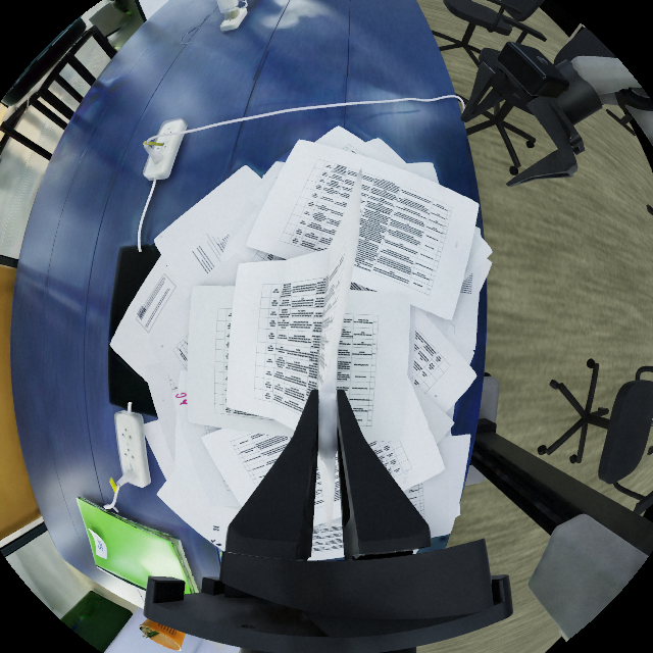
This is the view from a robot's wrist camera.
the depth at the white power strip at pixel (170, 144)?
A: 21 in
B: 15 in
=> B
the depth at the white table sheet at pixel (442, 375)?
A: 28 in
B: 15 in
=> B
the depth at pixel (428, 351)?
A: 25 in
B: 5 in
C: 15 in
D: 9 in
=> C
